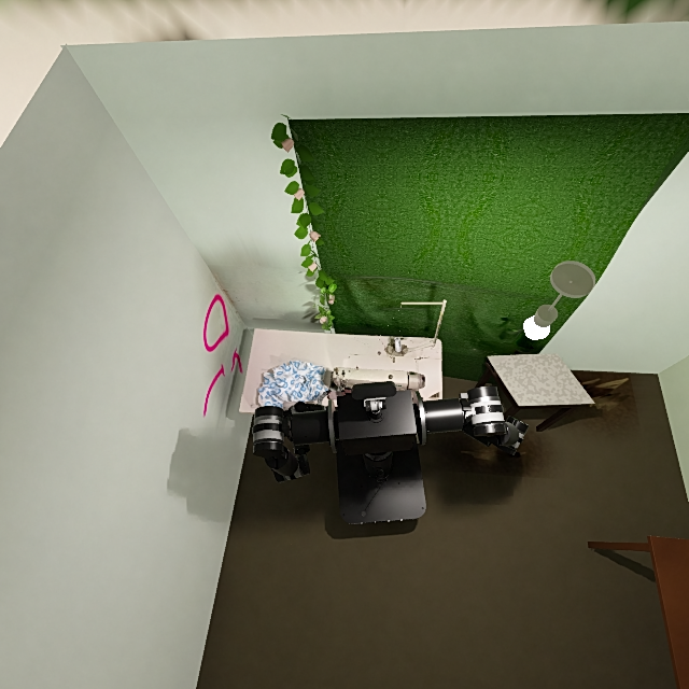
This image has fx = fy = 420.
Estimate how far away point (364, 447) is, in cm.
174.3
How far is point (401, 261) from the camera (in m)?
2.08
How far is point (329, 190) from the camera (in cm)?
172.5
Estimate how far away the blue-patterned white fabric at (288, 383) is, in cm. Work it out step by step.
Real span ≈ 41.1 cm
Opposite edges: (258, 390), (324, 376)
Span in the image = √((324 - 258)² + (390 - 376)²) = 67 px
Depth = focal length · real span / span in the image = 420 · 41.1 / 67 = 257.6 cm
